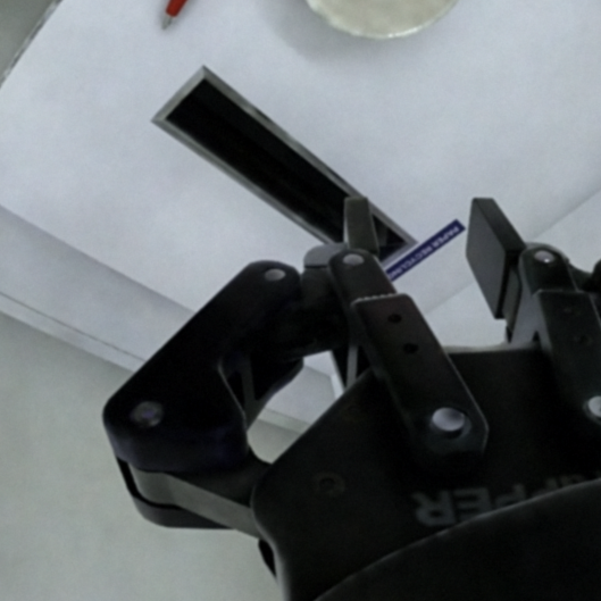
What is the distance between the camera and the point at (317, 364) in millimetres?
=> 782
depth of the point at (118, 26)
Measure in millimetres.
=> 383
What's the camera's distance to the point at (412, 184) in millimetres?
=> 557
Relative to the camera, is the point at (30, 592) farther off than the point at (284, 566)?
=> yep
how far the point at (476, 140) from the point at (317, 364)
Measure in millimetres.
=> 392
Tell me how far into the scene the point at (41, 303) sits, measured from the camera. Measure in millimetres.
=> 479
